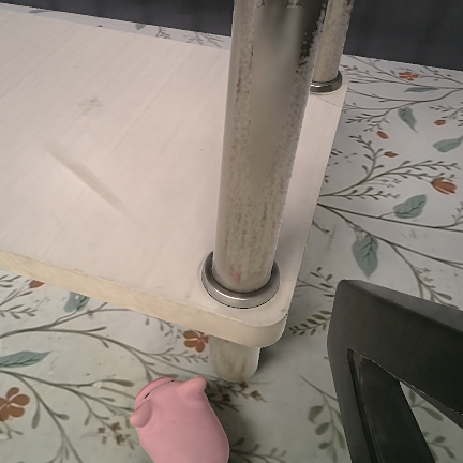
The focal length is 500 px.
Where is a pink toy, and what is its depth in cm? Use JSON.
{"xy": [193, 435], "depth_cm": 18.6}
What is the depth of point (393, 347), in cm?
6.3
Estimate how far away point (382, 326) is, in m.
0.07
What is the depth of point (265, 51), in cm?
11.8
